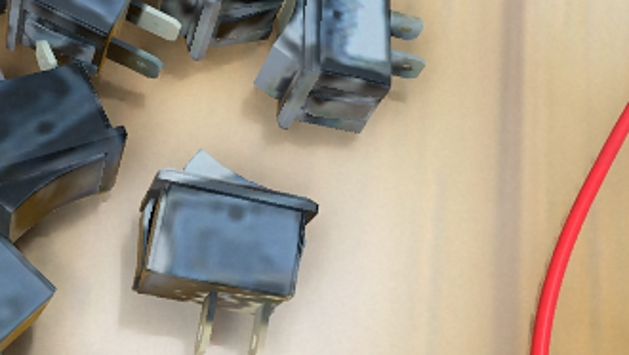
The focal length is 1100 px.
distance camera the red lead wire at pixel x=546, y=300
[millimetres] 160
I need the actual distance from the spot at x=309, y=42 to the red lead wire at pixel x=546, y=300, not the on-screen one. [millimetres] 51
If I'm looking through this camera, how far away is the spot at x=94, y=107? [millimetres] 142
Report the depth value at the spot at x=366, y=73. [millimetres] 155
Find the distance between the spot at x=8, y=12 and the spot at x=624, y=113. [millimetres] 98
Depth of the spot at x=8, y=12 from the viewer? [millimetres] 148
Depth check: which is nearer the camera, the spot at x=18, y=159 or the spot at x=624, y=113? spot at x=18, y=159
